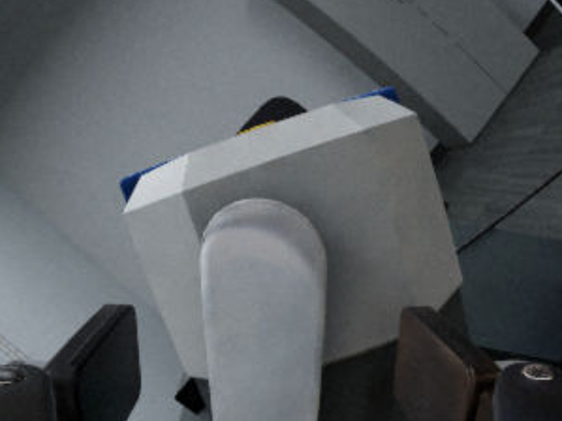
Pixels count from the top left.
**Question:** What distance is the spot at pixel (307,282) from the camera at (centimeters)? Format: JSON
**Answer:** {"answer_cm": 11.3}

**Question:** how far away is the spot at pixel (416,200) from the spot at pixel (307,282)
(in centimeters) Format: JSON
**Answer:** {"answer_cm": 4.3}

**Question:** Is the spot at pixel (412,406) at a shallower depth than the spot at pixel (354,393)? Format: JSON
**Answer:** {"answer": true}

**Question:** please estimate depth for the spot at pixel (337,279)
(in centimeters) Format: JSON
**Answer:** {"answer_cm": 12.3}

**Question:** If you stretched a string from the spot at pixel (412,406) straight to the spot at pixel (344,194), how long would it be (centimeters)? Format: JSON
**Answer:** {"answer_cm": 5.4}

**Question:** Tell me the distance between the camera and the spot at pixel (341,260). (in centimeters) Format: JSON
**Answer:** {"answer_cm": 12.2}

